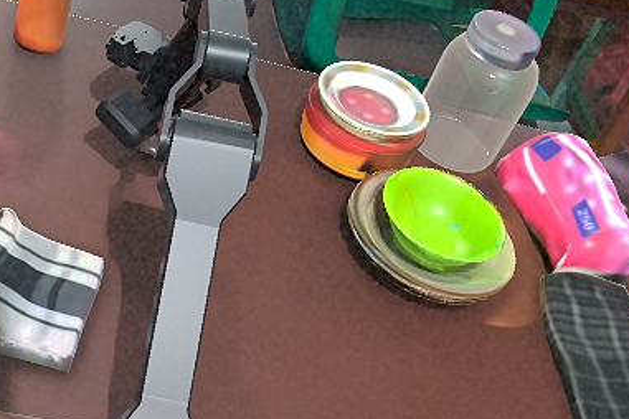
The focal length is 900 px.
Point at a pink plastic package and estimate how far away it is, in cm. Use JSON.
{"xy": [552, 190], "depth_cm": 115.9}
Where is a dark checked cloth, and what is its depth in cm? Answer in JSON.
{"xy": [624, 373], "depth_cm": 99.4}
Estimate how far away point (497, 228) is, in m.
1.055
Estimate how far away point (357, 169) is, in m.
1.124
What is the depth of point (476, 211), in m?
1.087
